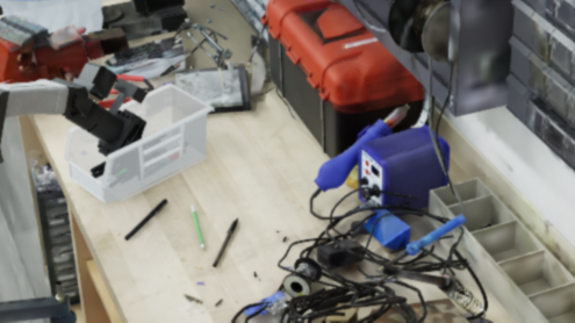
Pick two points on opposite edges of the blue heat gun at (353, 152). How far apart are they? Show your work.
Real span ≈ 24.5 cm
Edges: (312, 194), (400, 106)
Span in pixels = √((400 − 312)² + (194 − 106)²) = 124 px
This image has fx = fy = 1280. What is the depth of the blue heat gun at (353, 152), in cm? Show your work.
Distance from the camera = focal length × real span ÷ span in pixels = 1280 × 24.5 ÷ 124 = 252.9 cm
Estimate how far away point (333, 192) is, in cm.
259.1
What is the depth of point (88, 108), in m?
2.46
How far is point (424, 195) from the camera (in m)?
2.52
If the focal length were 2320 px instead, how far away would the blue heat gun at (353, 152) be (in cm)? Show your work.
Distance from the camera = focal length × real span ÷ span in pixels = 2320 × 24.5 ÷ 124 = 458.4 cm
